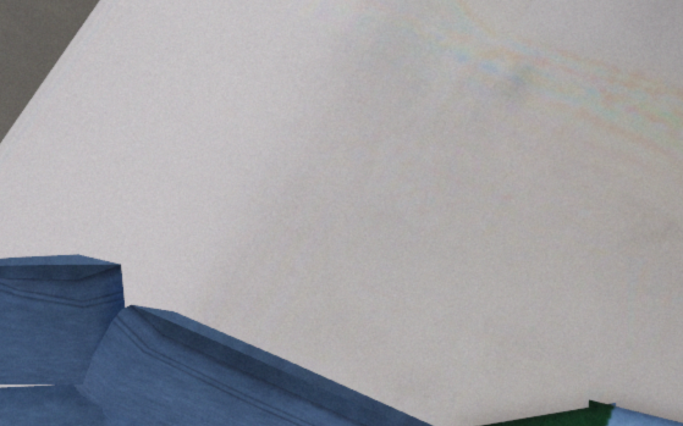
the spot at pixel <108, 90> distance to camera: 74.9 cm
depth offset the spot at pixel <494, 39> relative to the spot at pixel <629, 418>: 11.5 cm
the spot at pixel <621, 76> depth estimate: 66.4 cm
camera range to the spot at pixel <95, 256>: 69.9 cm
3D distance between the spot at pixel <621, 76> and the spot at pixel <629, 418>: 16.4 cm
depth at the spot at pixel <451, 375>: 61.6 cm
